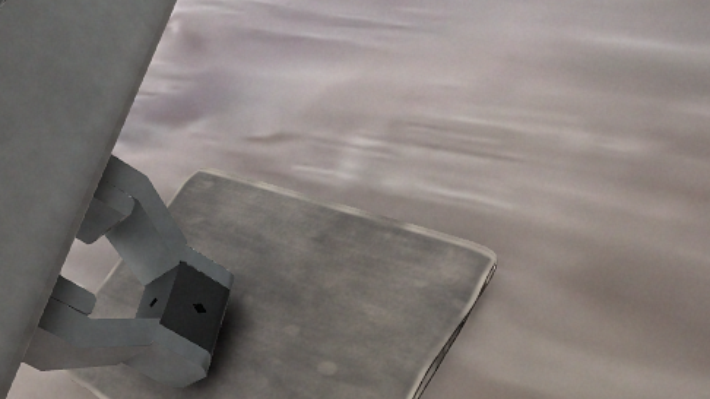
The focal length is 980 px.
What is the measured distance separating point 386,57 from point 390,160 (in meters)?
0.05

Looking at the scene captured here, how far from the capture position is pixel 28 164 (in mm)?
218

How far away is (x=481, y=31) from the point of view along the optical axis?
0.30m

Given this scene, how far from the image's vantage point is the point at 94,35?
0.24m

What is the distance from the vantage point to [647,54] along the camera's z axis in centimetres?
27.0

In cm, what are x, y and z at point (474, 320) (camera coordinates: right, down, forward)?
(2.8, 2.9, 23.3)

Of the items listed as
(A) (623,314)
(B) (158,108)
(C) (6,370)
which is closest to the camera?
(C) (6,370)

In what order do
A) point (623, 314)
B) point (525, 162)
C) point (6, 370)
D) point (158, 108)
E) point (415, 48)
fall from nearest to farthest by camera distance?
1. point (6, 370)
2. point (623, 314)
3. point (525, 162)
4. point (415, 48)
5. point (158, 108)

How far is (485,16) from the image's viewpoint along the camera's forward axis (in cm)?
30.7

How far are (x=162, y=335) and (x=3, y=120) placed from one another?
0.06 meters

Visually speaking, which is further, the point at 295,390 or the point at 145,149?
the point at 145,149

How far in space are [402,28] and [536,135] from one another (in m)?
0.07

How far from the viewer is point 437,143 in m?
0.28

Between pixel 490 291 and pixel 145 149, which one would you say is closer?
pixel 490 291

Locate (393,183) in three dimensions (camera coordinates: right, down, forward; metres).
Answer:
(0.011, -0.004, 0.273)

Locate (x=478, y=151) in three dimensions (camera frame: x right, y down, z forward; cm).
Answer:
(3.4, -1.3, 26.9)

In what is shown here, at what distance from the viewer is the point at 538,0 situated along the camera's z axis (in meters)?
0.30

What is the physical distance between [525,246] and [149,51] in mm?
108

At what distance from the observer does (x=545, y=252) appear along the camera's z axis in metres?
0.24

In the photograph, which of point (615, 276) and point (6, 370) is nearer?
point (6, 370)

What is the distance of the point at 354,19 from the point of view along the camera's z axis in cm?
33.2

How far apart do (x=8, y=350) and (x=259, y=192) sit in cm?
10.6

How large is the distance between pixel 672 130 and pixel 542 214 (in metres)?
0.04
